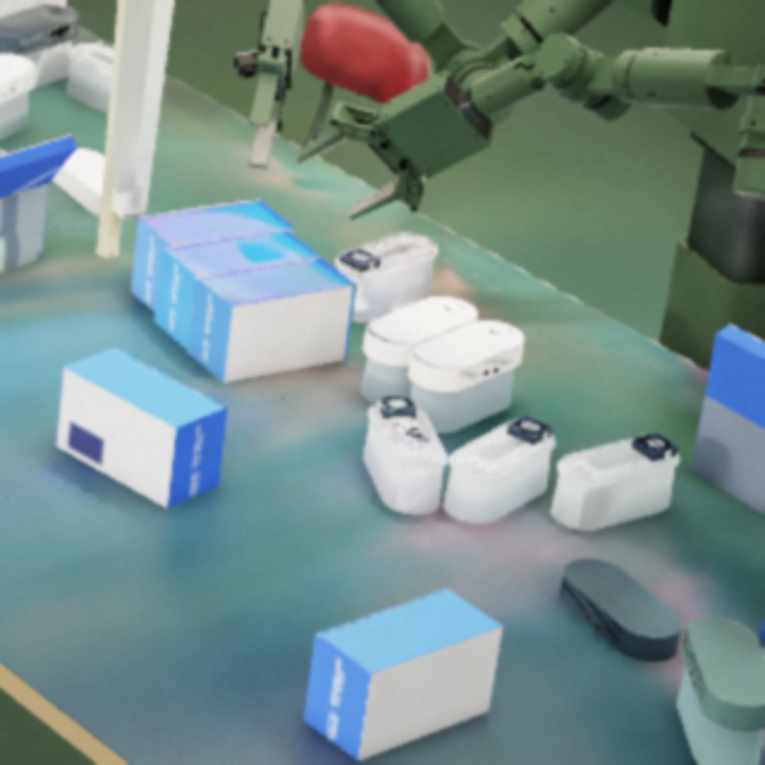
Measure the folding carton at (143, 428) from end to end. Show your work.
Actual span ≈ 20.0 cm
Edges: (62, 385), (219, 469)
Span in the image = √((219 - 62)² + (469 - 385)²) = 178 px
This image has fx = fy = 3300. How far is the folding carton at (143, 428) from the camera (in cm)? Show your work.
Depth = focal length × actual span / span in the image = 3300 × 20.0 / 178 = 370.8 cm
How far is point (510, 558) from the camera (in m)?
3.597
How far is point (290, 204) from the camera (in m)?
4.386
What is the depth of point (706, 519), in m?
3.717
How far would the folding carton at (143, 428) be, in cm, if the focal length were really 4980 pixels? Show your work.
Depth = focal length × actual span / span in the image = 4980 × 20.0 / 178 = 559.6 cm
